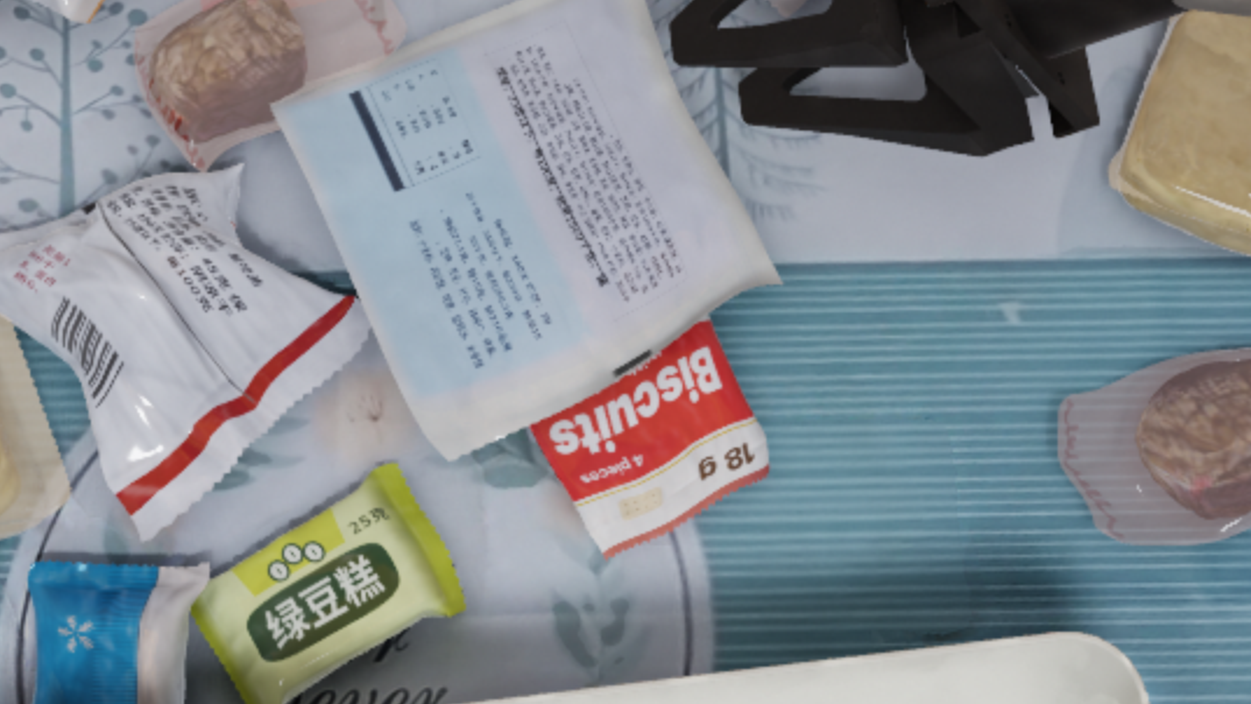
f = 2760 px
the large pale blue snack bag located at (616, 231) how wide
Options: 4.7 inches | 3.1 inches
4.7 inches
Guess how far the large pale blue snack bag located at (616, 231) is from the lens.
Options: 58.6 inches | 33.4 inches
33.4 inches
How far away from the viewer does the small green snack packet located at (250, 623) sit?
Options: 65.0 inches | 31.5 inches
31.5 inches
